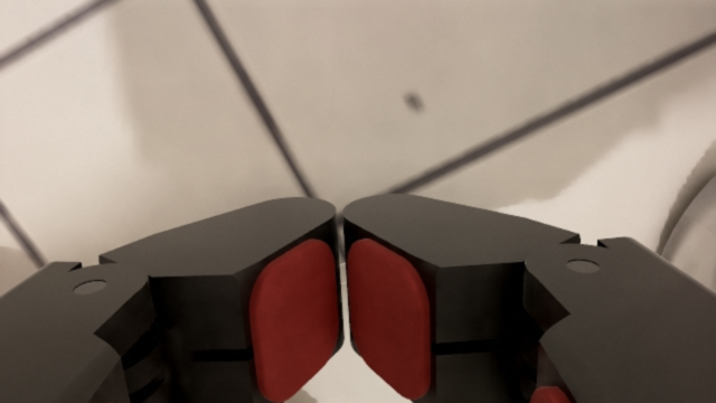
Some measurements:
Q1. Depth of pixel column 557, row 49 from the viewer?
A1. 19.1 cm.

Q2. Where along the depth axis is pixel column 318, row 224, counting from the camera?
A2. 14.2 cm.

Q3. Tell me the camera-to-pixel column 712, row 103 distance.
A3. 19.7 cm.

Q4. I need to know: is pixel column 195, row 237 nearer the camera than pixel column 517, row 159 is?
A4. Yes.

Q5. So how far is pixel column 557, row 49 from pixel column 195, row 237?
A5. 13.0 cm.

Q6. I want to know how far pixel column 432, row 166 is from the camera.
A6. 20.3 cm.

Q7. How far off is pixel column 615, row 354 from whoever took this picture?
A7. 8.3 cm.

